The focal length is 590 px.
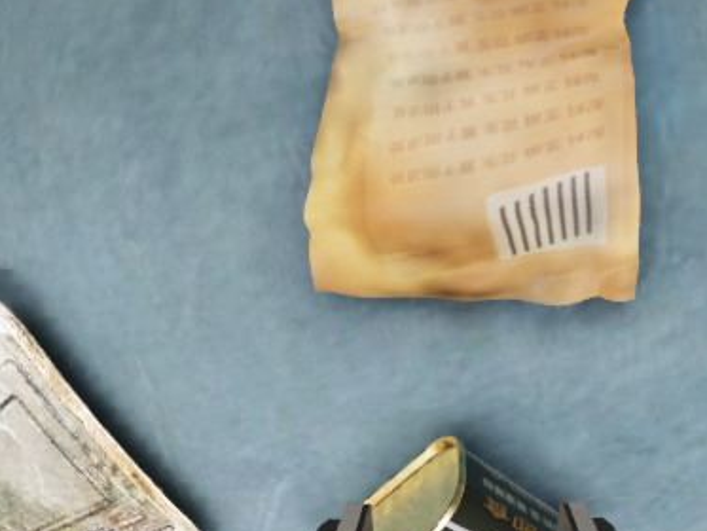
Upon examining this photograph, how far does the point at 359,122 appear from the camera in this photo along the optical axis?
18.3 cm

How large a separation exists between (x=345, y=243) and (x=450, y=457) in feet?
0.322

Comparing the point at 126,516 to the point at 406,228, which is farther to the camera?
the point at 126,516

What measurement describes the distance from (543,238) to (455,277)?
3.2 centimetres

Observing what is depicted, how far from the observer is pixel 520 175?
0.174 m

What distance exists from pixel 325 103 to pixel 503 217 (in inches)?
2.69

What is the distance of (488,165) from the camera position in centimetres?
17.3

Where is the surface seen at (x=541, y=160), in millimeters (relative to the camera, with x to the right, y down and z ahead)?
(57, -33, 173)

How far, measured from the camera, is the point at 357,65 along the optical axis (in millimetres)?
178

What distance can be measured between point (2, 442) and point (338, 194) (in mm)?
250

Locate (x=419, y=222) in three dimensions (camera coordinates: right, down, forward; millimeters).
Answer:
(20, -13, 180)

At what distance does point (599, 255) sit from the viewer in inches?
7.28

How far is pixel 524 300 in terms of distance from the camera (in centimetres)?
20.0

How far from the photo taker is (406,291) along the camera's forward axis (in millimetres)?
203

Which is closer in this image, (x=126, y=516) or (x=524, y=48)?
(x=524, y=48)

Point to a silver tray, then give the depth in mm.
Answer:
[6,418], 276 mm

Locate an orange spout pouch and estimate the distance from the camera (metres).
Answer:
(478, 116), 0.172 metres

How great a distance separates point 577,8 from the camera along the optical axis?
0.159 m
